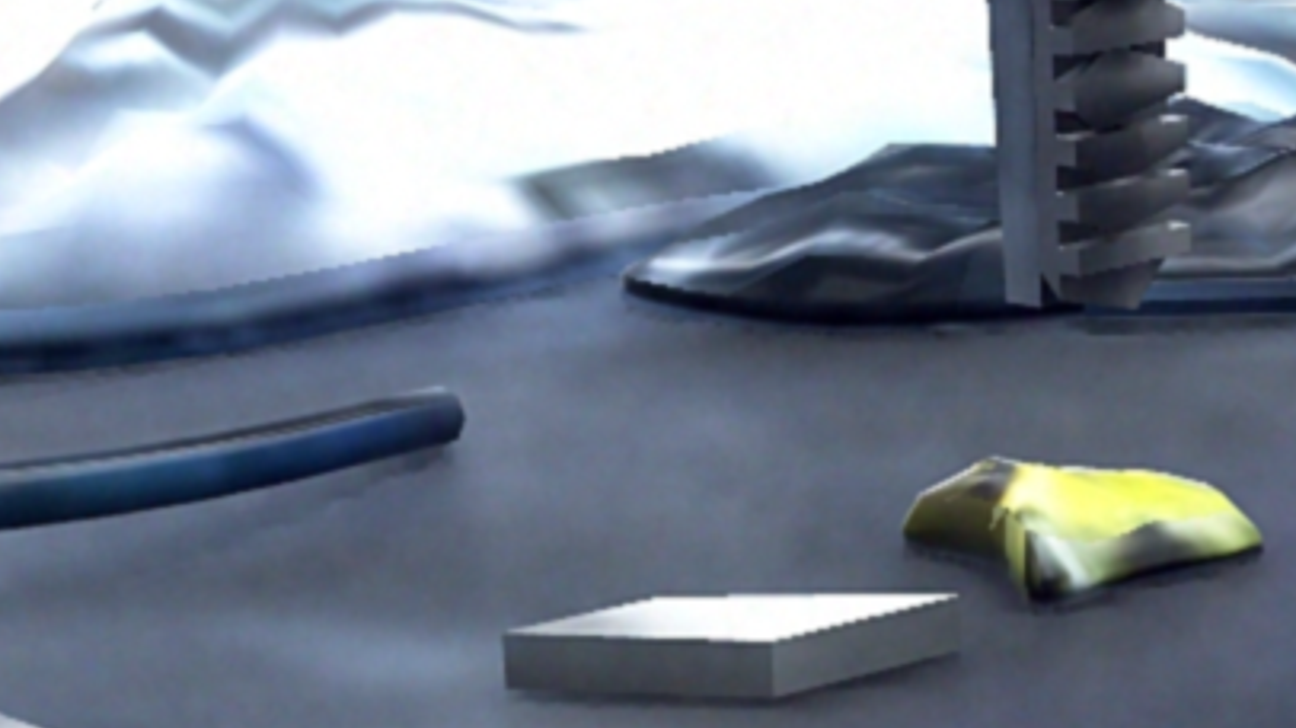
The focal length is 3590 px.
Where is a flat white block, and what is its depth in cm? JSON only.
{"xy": [601, 659], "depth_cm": 35.7}
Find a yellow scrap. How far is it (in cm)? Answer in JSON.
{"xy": [984, 506], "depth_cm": 39.7}
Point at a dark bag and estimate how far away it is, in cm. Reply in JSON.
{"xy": [847, 234], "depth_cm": 52.4}
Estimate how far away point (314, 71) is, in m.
0.592
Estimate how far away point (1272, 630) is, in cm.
37.1
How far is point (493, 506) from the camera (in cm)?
43.4
